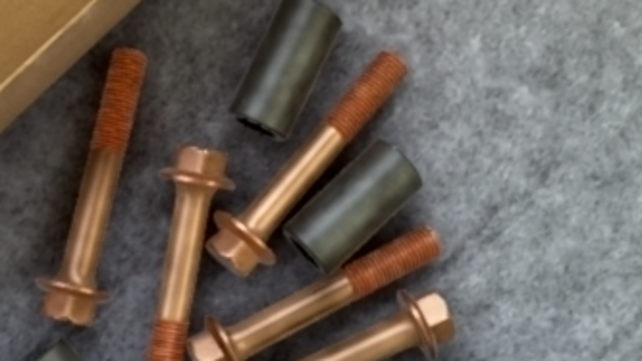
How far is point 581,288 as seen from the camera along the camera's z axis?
33.4 centimetres

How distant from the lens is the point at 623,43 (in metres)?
0.340

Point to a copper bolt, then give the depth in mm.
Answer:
(120, 89), 302 mm

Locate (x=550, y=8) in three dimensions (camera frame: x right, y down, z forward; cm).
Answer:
(6.4, -4.9, 33.6)

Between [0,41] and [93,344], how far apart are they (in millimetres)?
85

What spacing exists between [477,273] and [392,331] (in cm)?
3.5

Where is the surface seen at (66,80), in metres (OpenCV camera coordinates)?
(-0.069, -0.027, 0.310)

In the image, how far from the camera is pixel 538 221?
0.332 metres

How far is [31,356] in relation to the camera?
305 mm

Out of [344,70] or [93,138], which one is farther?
[344,70]

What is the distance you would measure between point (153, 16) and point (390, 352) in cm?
11.1

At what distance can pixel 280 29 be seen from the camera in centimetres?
30.5

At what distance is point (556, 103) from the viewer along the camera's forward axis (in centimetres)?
33.5

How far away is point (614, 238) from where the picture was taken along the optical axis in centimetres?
33.6

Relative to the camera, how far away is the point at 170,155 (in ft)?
1.031

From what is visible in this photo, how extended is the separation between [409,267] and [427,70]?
56 millimetres
